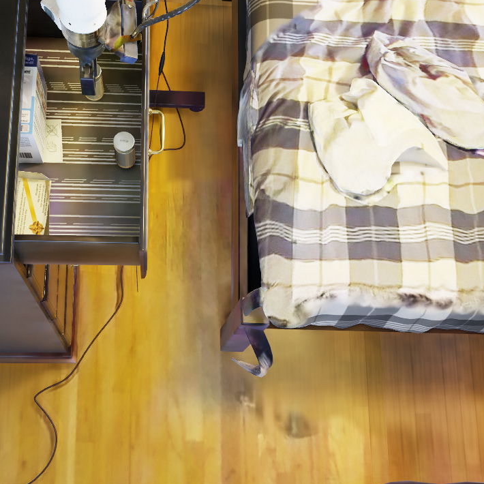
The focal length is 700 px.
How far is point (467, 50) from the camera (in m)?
2.145
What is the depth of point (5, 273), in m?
1.422
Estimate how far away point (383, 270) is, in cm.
194.5
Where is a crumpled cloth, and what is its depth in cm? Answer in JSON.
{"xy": [382, 124], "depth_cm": 197.5}
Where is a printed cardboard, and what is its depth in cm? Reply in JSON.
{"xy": [51, 156], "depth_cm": 152.8}
